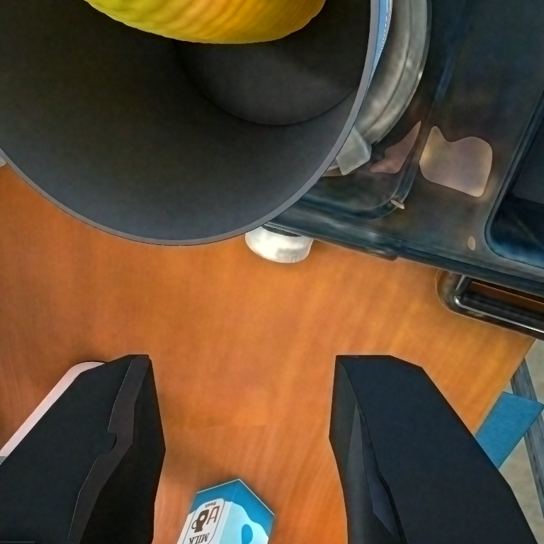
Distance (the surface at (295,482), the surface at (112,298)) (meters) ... 0.16
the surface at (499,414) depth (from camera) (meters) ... 0.49
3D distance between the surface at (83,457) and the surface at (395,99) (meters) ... 0.12
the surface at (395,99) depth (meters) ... 0.14
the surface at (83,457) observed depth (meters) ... 0.07
